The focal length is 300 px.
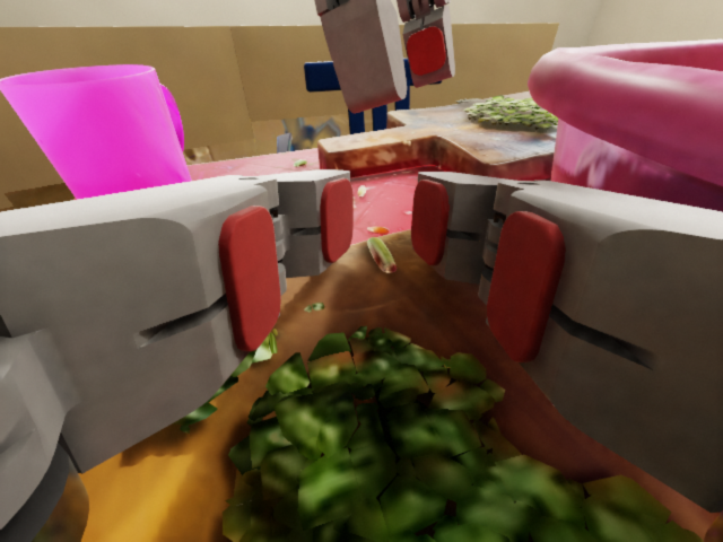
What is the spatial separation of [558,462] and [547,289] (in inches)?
2.28

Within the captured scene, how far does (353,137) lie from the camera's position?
0.33 metres

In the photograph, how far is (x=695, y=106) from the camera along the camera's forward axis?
0.207 ft

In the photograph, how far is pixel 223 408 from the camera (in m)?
0.09

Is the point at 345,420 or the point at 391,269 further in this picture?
the point at 391,269

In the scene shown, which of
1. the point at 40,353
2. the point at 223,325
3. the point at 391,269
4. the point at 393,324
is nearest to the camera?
the point at 40,353

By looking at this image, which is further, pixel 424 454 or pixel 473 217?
pixel 473 217

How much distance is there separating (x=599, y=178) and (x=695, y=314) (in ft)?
0.31

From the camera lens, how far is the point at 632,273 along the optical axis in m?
0.04

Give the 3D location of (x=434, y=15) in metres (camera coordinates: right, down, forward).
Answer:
(0.059, -0.206, 0.245)

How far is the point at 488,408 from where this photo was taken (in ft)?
0.28

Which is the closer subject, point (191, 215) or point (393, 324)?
point (191, 215)

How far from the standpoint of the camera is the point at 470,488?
0.224 feet

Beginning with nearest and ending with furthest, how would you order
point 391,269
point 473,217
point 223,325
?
point 223,325 → point 473,217 → point 391,269

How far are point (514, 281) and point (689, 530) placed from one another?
7.2 cm

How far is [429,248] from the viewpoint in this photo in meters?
0.12

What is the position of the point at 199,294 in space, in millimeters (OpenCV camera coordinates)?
(-28, 4, 52)

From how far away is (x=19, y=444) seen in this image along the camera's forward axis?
0.03 m

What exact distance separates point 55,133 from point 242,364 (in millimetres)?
232

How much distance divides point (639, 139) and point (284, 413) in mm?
109

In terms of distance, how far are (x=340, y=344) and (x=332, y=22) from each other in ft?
0.57

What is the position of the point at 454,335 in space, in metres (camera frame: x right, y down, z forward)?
(0.035, 0.025, 0.116)

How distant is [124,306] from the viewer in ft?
0.15
